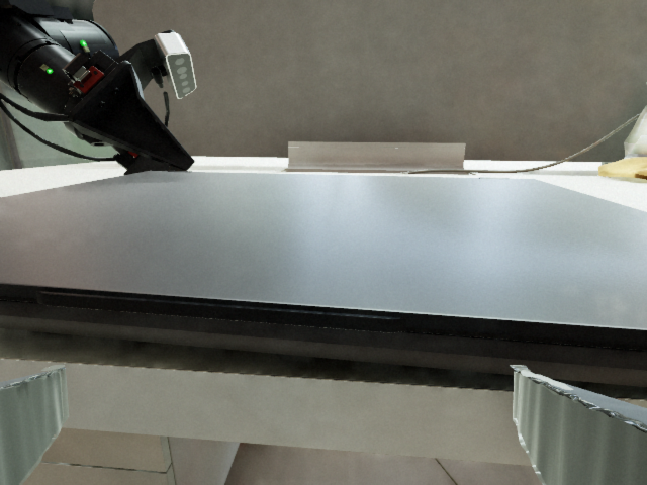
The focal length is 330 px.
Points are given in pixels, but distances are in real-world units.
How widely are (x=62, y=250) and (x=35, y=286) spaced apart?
1.18 inches

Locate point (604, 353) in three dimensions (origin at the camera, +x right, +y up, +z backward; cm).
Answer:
(6.1, -2.4, -7.2)

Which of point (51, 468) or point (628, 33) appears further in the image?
point (628, 33)

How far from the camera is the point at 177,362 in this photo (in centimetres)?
9.6

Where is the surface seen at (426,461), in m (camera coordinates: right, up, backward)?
(0.269, -0.574, -0.873)

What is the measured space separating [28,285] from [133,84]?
0.788ft

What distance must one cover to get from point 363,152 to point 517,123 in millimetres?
326

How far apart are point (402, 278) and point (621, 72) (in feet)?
2.84

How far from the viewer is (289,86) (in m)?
0.71

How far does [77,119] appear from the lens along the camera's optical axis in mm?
239

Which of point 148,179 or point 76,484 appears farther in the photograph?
point 76,484

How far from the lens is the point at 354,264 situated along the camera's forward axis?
101 mm

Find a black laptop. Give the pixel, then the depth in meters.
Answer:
(495,282), 0.089 meters

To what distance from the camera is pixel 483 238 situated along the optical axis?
125mm

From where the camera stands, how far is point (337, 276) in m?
0.09

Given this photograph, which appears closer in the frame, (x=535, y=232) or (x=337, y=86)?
(x=535, y=232)

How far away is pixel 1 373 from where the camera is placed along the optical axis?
0.10 meters

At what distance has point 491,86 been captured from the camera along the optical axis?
67.8 centimetres
